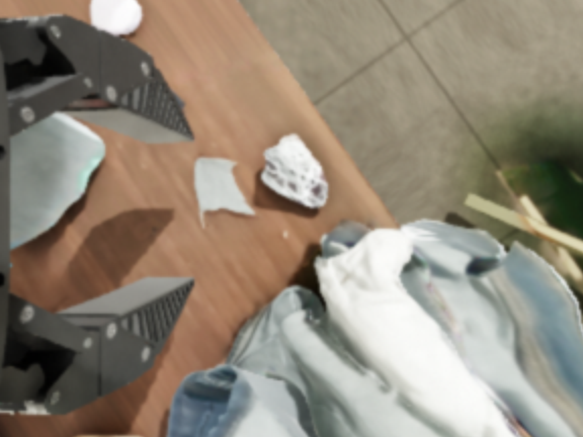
In the actual world, the point at [237, 355] is how far from the point at [96, 37]? -> About 18.8 cm.
Which object, the grey fabric scrap located at [215, 170] or the point at [158, 336], has more distance to the camera? -> The grey fabric scrap located at [215, 170].
Find the distance between the point at [100, 59] and the camera. -> About 12.1 cm.
Range to the point at [250, 365]? -> About 20.6 cm.
